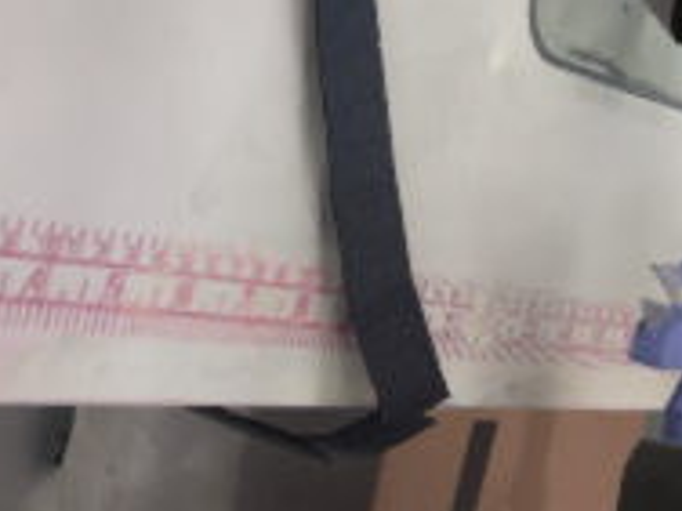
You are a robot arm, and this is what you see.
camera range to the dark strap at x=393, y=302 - 0.445 metres
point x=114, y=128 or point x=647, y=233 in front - point x=114, y=128
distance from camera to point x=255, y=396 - 0.427 metres
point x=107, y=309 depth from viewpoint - 0.372 metres
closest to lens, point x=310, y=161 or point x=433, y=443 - point x=310, y=161
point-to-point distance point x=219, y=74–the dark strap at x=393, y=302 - 0.095 metres
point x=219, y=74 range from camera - 0.385 metres
